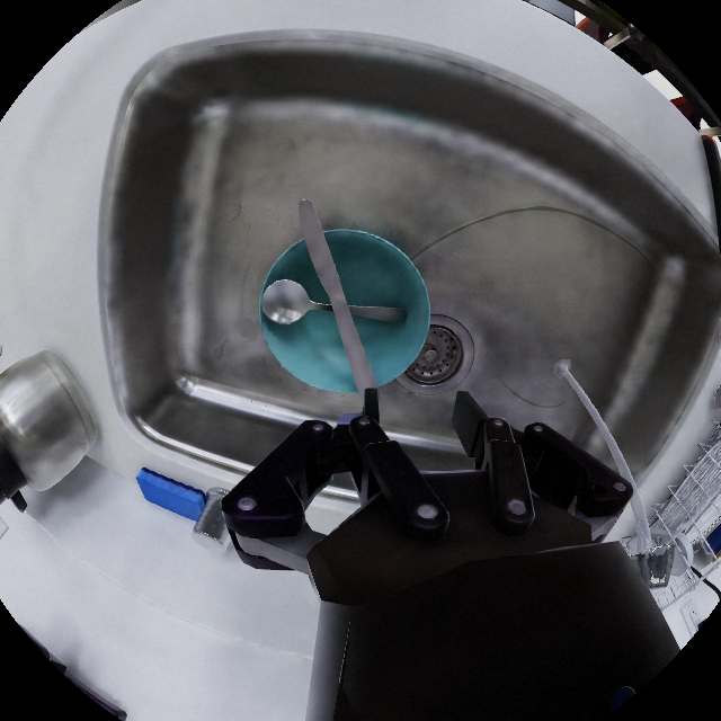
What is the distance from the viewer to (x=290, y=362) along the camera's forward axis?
0.322m

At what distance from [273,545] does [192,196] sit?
37.8cm

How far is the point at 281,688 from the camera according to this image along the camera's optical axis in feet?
0.529

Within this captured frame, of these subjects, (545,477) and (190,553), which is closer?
(545,477)

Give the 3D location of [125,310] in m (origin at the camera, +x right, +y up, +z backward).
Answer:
(-0.257, 0.055, -0.252)

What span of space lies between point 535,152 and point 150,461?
0.579 metres

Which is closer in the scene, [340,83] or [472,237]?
[340,83]

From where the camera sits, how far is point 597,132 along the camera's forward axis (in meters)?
0.138

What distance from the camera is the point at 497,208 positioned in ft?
0.941

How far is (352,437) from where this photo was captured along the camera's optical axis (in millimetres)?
116

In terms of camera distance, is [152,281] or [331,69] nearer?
[331,69]

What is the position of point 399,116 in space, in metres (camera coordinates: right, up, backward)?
(0.041, 0.257, -0.238)

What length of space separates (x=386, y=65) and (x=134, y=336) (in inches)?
14.64

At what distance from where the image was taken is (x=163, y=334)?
0.336 m

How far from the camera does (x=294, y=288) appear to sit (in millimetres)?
290

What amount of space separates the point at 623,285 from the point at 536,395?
0.704 feet

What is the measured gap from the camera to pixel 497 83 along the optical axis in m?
0.139
